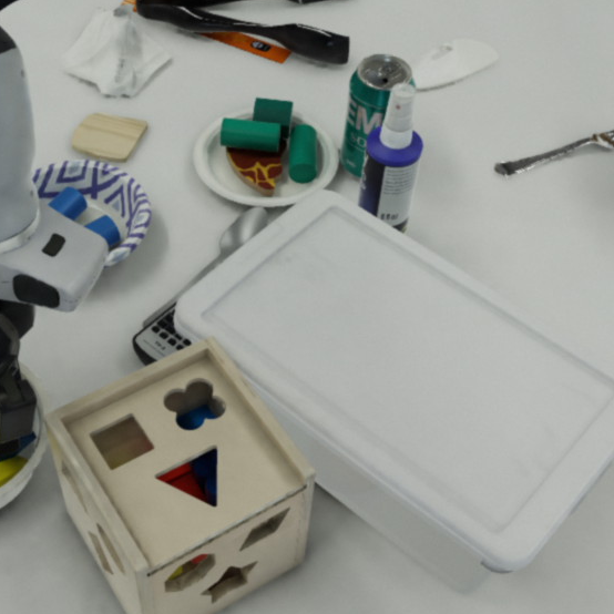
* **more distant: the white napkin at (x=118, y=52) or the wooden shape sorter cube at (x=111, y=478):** The white napkin
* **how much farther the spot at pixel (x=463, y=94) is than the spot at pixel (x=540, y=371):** 39.4 cm
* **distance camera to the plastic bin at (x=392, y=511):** 76.7 cm
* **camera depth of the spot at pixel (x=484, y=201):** 107.5 cm
